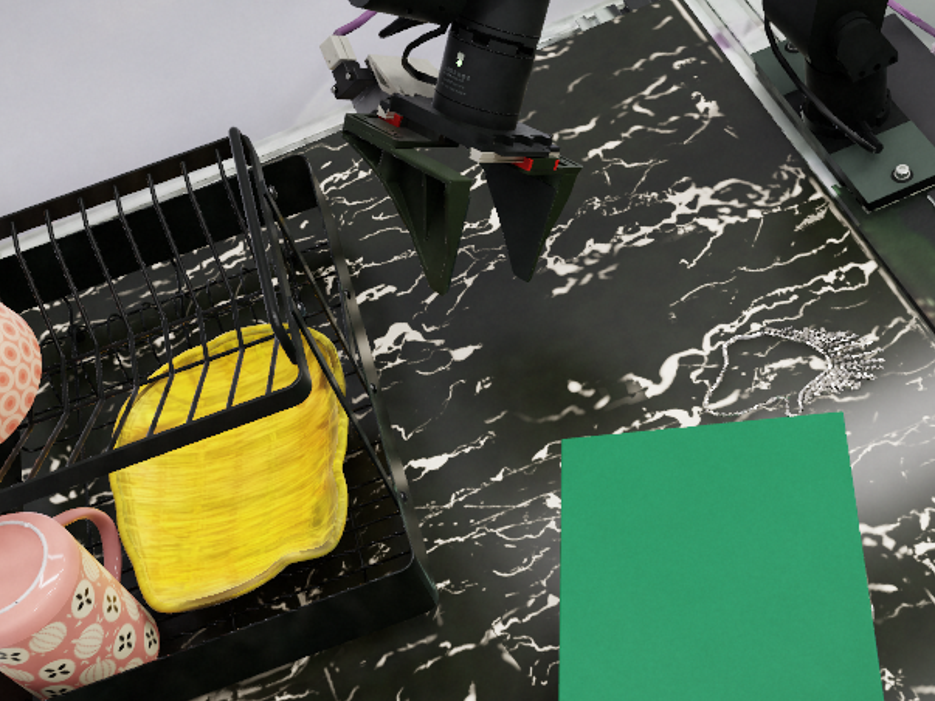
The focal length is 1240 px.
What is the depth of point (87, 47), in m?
1.051
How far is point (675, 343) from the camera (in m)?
0.911
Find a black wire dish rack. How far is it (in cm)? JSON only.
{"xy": [238, 649], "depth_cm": 76.2}
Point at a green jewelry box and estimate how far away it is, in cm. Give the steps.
Position in the image: (760, 546)
Endpoints: (559, 637), (872, 622)
Span in pixels = √((872 − 559)² + (637 − 622)²) = 313 px
Physical span ≈ 17.2 cm
Depth = focal length × physical span ÷ span in pixels = 1240 × 17.2 ÷ 313 = 68.1 cm
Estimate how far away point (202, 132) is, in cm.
115.3
